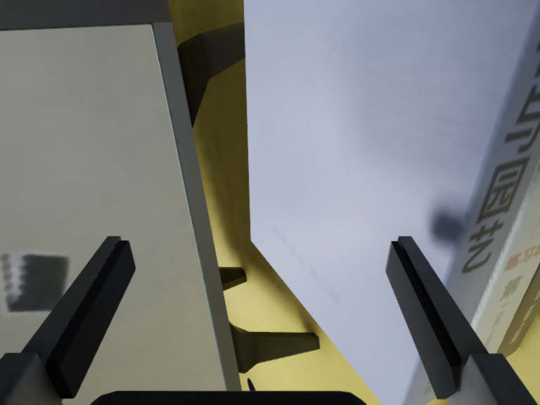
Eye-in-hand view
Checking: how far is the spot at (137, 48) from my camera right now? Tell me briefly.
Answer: Around 275 millimeters.
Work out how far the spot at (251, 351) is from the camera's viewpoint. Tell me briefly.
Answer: Approximately 417 millimeters.
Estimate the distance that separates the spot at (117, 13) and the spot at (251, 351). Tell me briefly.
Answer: About 356 millimeters apart.
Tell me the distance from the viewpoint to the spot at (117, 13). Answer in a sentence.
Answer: Its depth is about 265 millimeters.
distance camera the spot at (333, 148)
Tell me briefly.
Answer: 164 millimeters, roughly.
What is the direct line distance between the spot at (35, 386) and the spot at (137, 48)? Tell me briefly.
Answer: Roughly 259 millimeters in a straight line.
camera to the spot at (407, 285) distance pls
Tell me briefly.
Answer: Roughly 101 millimeters.
